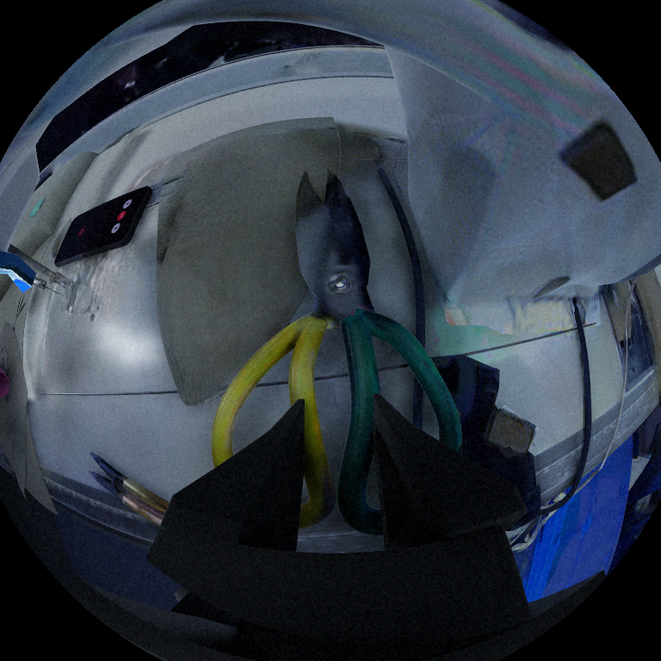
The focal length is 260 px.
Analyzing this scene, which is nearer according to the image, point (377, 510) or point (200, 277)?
point (377, 510)

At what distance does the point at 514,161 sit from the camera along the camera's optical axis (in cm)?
4.3

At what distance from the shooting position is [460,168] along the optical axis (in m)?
0.062

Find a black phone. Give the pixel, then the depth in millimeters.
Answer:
(113, 219), 177 millimeters

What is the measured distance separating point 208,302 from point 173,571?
0.148m

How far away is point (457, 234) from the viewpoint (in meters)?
0.097

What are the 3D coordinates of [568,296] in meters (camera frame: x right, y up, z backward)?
(0.195, 0.028, -0.144)

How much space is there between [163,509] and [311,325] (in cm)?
15.0

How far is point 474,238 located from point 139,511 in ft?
0.798

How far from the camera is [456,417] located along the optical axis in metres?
0.104

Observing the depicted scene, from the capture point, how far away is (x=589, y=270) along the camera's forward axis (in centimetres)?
10.0

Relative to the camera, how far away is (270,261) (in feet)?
0.513

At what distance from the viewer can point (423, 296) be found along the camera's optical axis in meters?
0.146

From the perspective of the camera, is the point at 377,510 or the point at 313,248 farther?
the point at 313,248

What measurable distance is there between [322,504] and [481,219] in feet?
0.424

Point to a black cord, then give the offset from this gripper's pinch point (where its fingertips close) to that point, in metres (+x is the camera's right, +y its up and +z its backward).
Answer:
(412, 255), offset (0.049, 0.083, -0.042)

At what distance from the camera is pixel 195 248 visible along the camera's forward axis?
162 mm

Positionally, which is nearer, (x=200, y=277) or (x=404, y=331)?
(x=404, y=331)

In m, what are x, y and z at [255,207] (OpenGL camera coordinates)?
(-0.056, 0.091, -0.169)

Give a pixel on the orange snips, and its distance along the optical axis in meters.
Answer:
[151, 504], 0.108 meters
